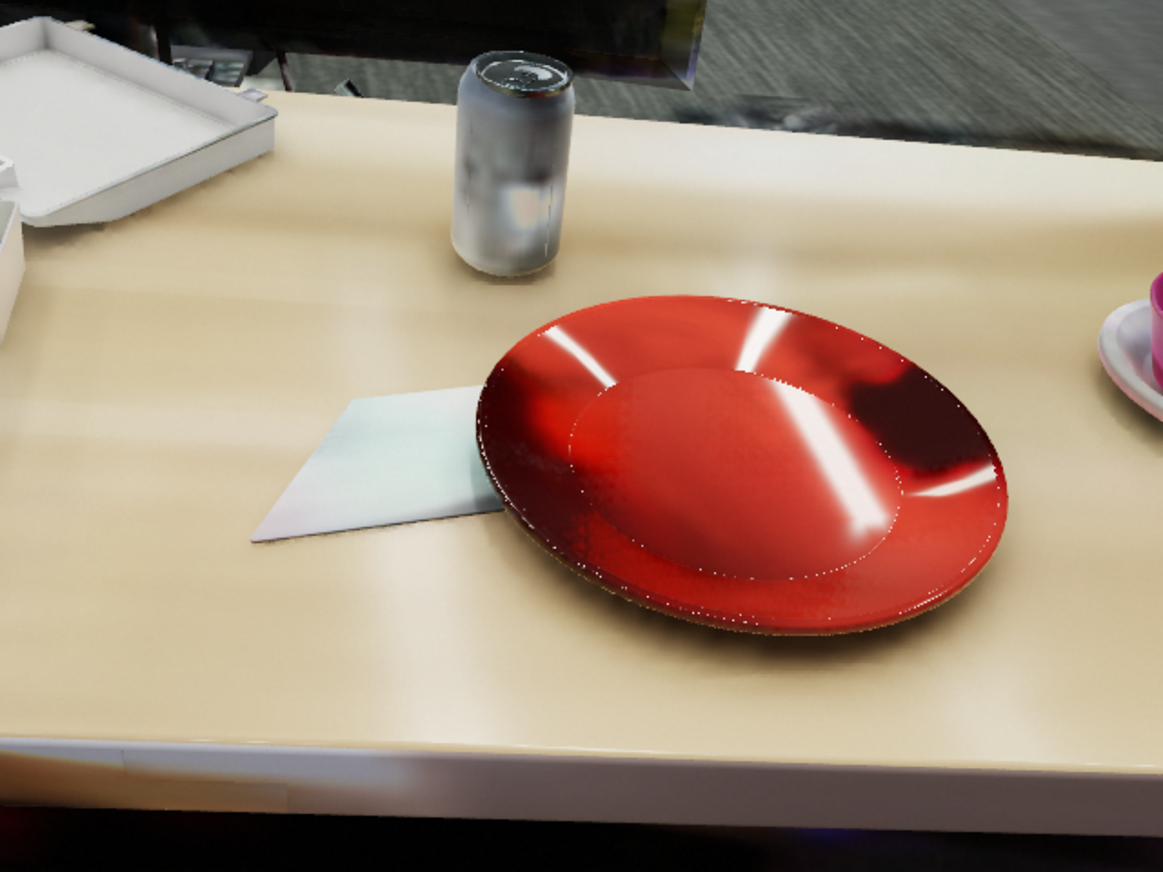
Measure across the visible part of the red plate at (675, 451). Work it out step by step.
True size ~ 25.4 cm
Edge pixels: (478, 399), (1003, 530)
Size in pixels = sqrt((1003 - 478)**2 + (530 - 399)**2) = 541 px
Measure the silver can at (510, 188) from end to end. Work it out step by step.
True size ~ 12.7 cm
Edge pixels: (507, 275), (517, 51)
Size in pixels = sqrt((517 - 507)**2 + (275 - 51)**2) = 224 px
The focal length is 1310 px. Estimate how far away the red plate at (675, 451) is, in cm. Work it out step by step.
Distance from the camera = focal length * true size / size in pixels = 1310 * 25.4 / 541 = 61.5 cm
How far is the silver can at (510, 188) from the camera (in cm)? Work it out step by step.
Distance from the camera = focal length * true size / size in pixels = 1310 * 12.7 / 224 = 74.3 cm
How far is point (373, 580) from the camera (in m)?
0.57
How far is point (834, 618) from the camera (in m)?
0.54
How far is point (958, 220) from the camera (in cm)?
90.2
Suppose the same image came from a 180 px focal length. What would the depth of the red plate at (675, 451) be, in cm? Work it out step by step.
Distance from the camera = focal length * true size / size in pixels = 180 * 25.4 / 541 = 8.5 cm
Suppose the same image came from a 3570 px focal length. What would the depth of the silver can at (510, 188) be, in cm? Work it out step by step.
Distance from the camera = focal length * true size / size in pixels = 3570 * 12.7 / 224 = 202.4 cm
